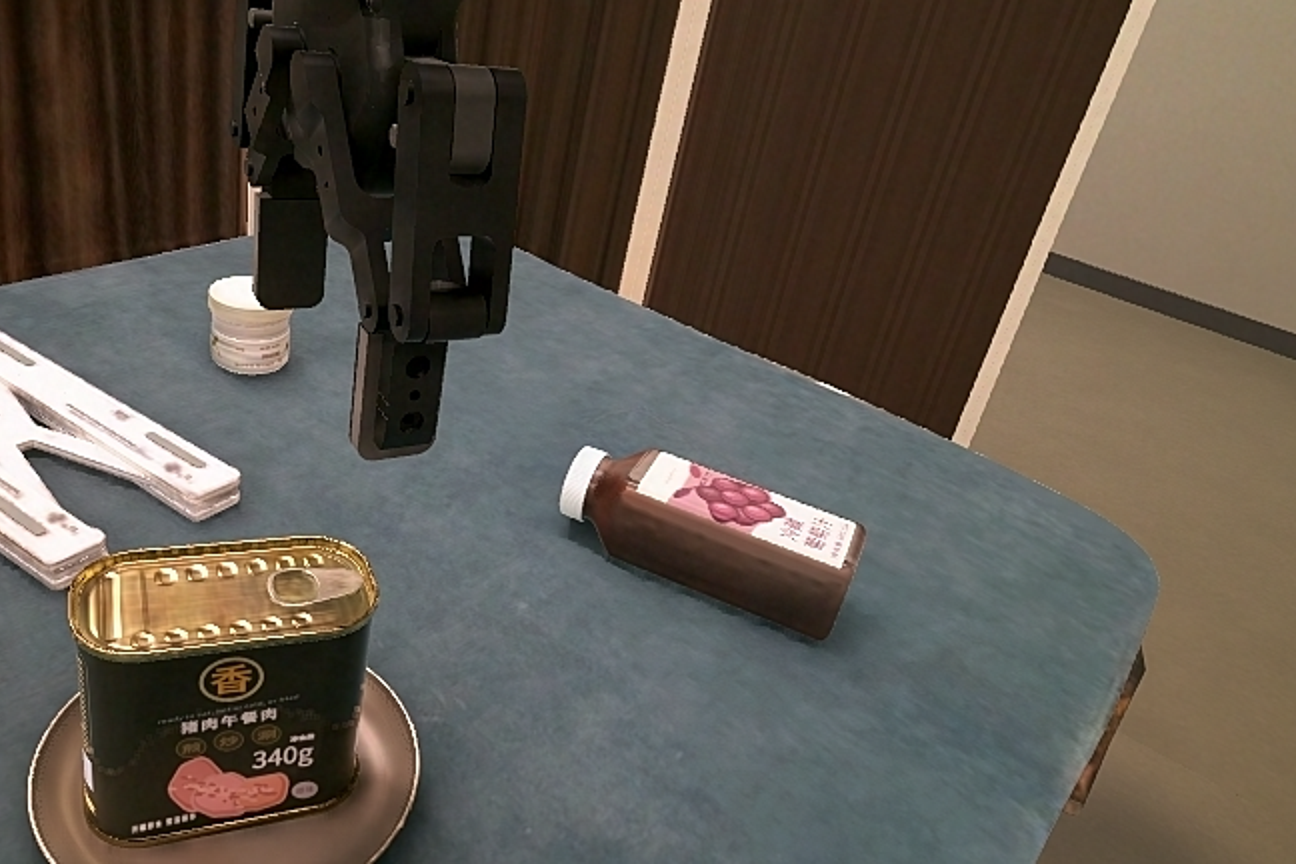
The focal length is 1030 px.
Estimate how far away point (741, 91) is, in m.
1.272
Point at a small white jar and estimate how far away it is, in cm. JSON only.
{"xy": [233, 339], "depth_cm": 65.2}
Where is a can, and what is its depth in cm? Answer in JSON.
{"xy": [279, 683], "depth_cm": 34.4}
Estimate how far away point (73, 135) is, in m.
1.005
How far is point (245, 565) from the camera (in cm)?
36.6
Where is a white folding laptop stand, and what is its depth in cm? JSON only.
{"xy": [133, 439], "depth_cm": 55.4}
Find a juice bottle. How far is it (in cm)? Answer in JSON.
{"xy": [679, 519], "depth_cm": 52.8}
